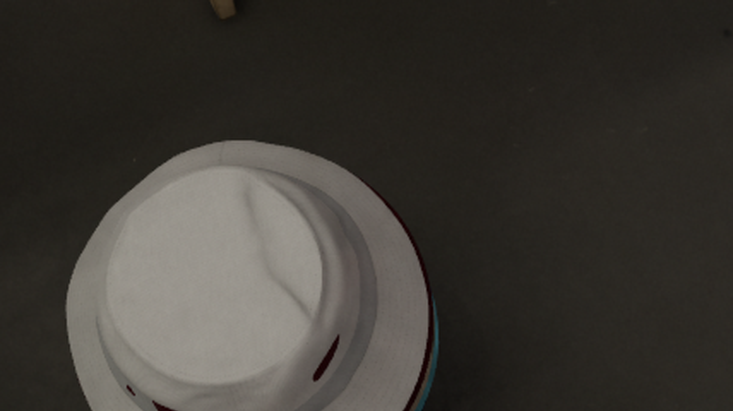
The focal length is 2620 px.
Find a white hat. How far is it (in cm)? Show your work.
Pixel: (178, 286)
Edge pixels: (77, 373), (417, 260)
Span in the image = √((417 - 77)² + (373 - 260)²) = 358 px
True span ≈ 23.2 cm
Distance from the camera = focal length · true span / span in the image = 2620 · 23.2 / 358 = 169.8 cm
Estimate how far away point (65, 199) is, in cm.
198.7
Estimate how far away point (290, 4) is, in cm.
203.5
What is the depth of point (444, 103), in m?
2.006
